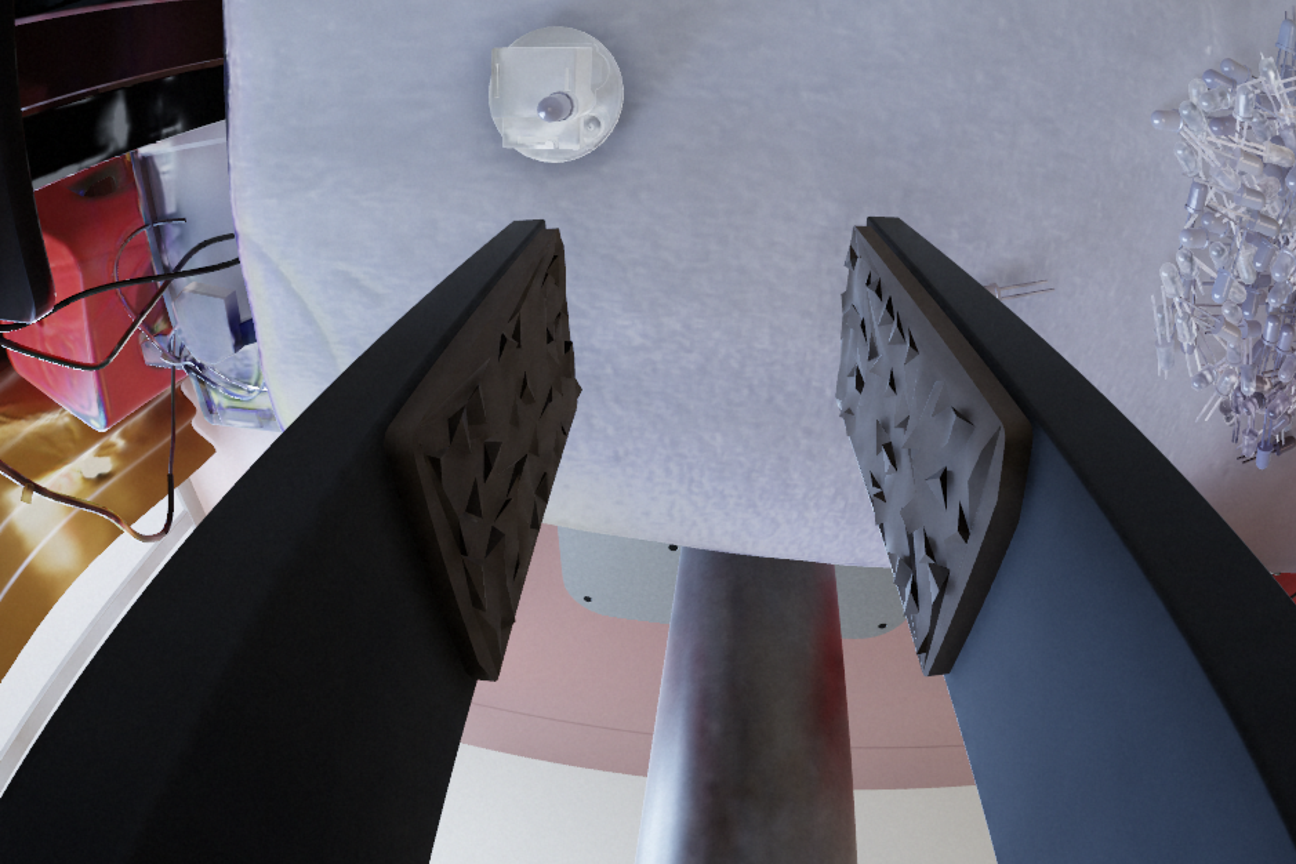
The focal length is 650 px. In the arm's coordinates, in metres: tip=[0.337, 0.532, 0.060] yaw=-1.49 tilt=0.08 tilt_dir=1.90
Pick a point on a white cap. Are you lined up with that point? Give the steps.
White cap: pixel (516, 65)
Where the gripper would land: (727, 193)
Offset right in the picture ≈ -0.039 m
Offset up in the picture ≈ 0.030 m
Picture right, in the arm's axes = (cos(yaw), sin(yaw)) = (cos(-1.49), sin(-1.49)) = (0.081, -0.997)
Picture up, in the arm's axes = (-sin(yaw), cos(yaw)) = (0.997, 0.081)
Move = offset right × picture right + offset up × picture up = -0.039 × (0.081, -0.997) + 0.030 × (0.997, 0.081) = (0.027, 0.041) m
New position = tip + move = (0.337, 0.532) + (0.027, 0.041) = (0.364, 0.573) m
Length of the move = √(0.027² + 0.041²) = 0.049 m
Lined up (within 0.02 m)? 0.049 ≥ 0.02, so no
